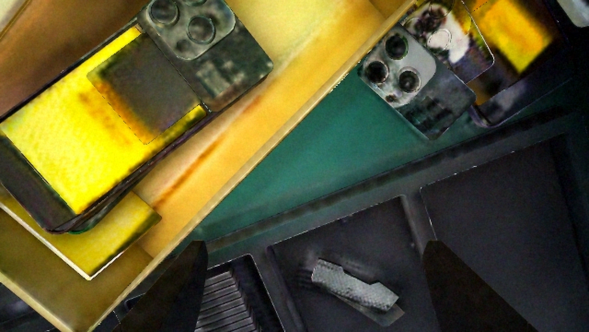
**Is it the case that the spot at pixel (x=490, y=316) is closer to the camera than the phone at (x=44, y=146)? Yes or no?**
Yes.

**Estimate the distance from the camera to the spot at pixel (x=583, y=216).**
The camera is 0.214 m from the spot at pixel (x=583, y=216).

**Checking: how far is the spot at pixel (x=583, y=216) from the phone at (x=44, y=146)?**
Estimated: 0.330 m.

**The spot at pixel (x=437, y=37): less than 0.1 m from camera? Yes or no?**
No.

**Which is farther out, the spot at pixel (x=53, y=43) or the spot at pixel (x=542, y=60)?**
The spot at pixel (x=542, y=60) is farther.

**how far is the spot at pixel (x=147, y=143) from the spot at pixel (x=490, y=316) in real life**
About 0.171 m.

